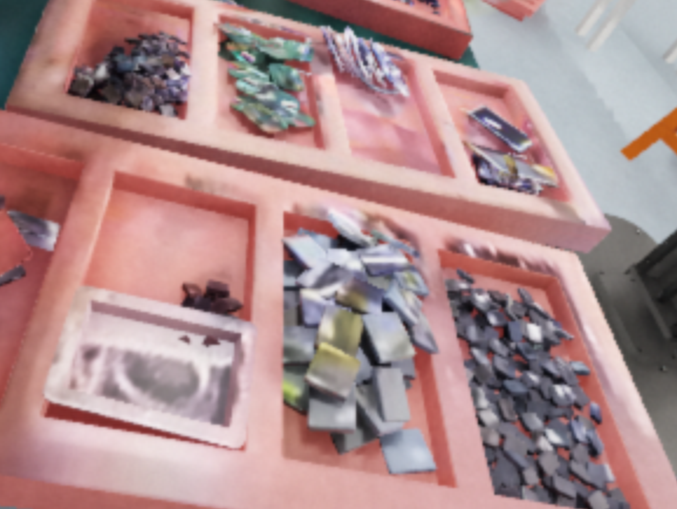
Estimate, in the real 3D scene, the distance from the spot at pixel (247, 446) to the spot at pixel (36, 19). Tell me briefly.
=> Around 41.4cm, point to point.
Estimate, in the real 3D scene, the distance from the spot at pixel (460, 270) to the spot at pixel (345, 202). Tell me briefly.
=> Around 9.1cm, point to point.
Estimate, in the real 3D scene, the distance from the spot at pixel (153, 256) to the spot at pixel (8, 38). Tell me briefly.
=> Around 26.0cm, point to point.
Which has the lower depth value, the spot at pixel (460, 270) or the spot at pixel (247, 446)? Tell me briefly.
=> The spot at pixel (247, 446), I think.
